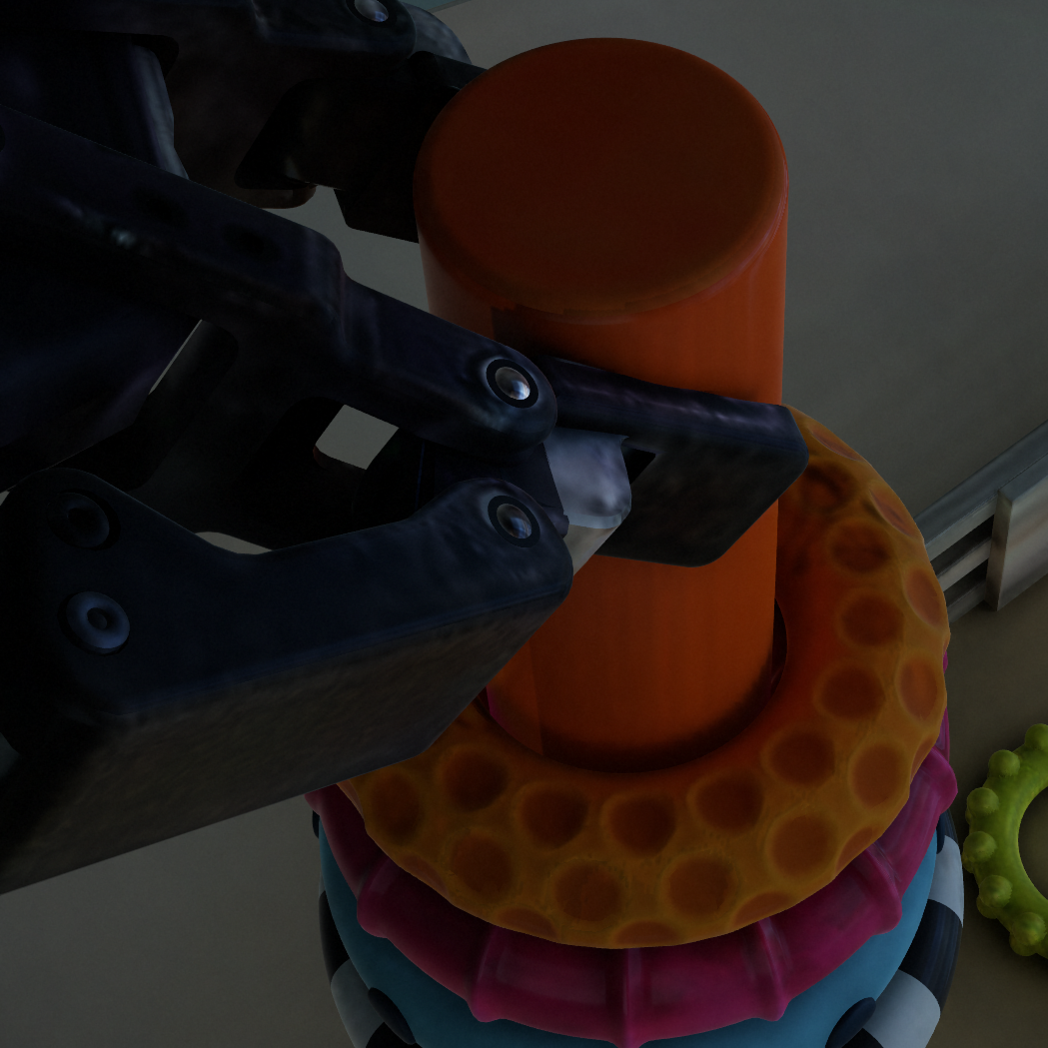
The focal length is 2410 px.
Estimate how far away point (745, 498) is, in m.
0.262
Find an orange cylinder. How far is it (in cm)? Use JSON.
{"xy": [605, 243], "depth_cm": 24.5}
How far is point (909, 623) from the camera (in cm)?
32.5
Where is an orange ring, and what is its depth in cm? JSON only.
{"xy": [726, 826], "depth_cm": 30.8}
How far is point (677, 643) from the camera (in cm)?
29.6
